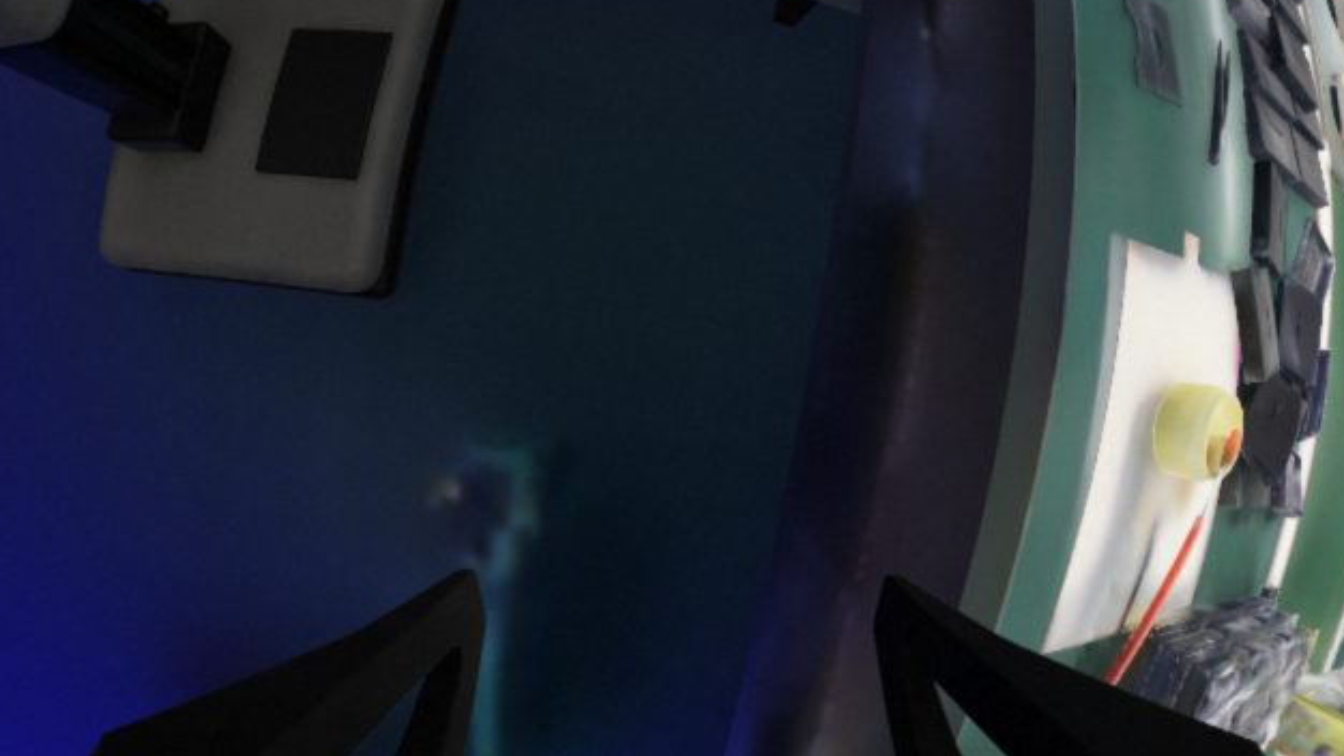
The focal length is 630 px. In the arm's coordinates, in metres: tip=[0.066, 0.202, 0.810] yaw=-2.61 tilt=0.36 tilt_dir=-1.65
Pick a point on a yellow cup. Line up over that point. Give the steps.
Yellow cup: pixel (1181, 413)
Going straight down, the gripper lands at: (564, 346)
Gap right in the picture ~ 0.318 m
Gap up in the picture ~ 0.009 m (as if seen from straight overhead; perspective puts the point's pixel below the landing spot)
Picture right, in the arm's axes = (cos(yaw), sin(yaw)) = (cos(-2.61), sin(-2.61)) = (-0.862, -0.507)
Picture up, in the arm's axes = (-sin(yaw), cos(yaw)) = (0.507, -0.862)
Move = gap right * picture right + gap up * picture up = 0.318 * (-0.862, -0.507) + 0.009 * (0.507, -0.862) = (-0.270, -0.169) m
Goal = tip + move = (0.066, 0.202) + (-0.270, -0.169) = (-0.204, 0.033) m
Distance to move = sqrt((-0.270)**2 + (-0.169)**2) = 0.319 m
Lined up already (within 0.02 m)? 0.319 >= 0.02, so no
